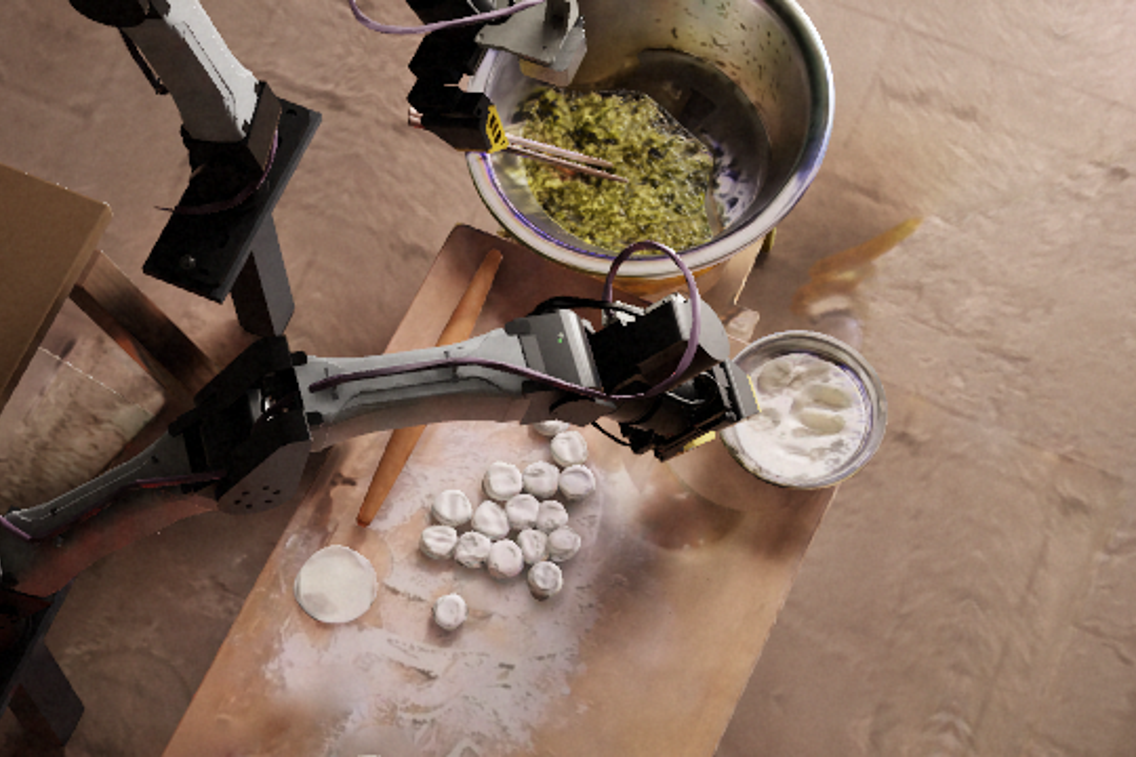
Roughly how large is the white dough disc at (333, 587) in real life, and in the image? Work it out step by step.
True span ≈ 7.1 cm
Edge pixels: (307, 614), (364, 557)
Apparent span = √((364 − 307)² + (614 − 557)²) = 81 px
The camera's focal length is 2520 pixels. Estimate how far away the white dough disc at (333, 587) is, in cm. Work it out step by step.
Distance from the camera = focal length × true span ÷ apparent span = 2520 × 7.1 ÷ 81 = 220.9 cm
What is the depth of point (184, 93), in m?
2.130
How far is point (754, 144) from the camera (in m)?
2.374
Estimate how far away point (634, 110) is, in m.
2.374
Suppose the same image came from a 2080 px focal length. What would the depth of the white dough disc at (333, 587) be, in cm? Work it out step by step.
Distance from the camera = focal length × true span ÷ apparent span = 2080 × 7.1 ÷ 81 = 182.3 cm
